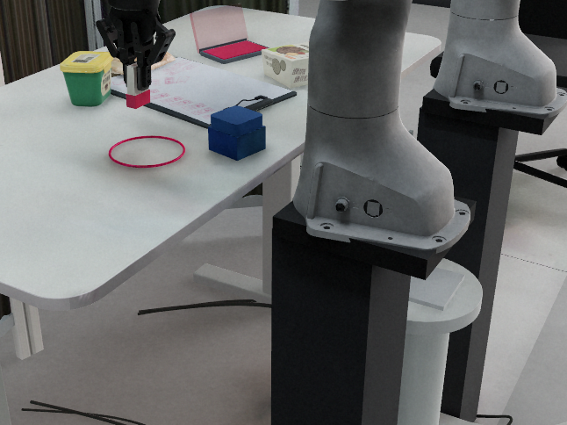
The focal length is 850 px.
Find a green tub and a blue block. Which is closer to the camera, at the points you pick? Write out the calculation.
Green tub: at (90, 87), depth ≈ 143.5 cm
Blue block: at (240, 133), depth ≈ 124.6 cm
Depths: 124.6 < 143.5
Closer to the camera: blue block
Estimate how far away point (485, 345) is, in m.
1.740
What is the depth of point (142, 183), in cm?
119.4
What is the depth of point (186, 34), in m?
1.853
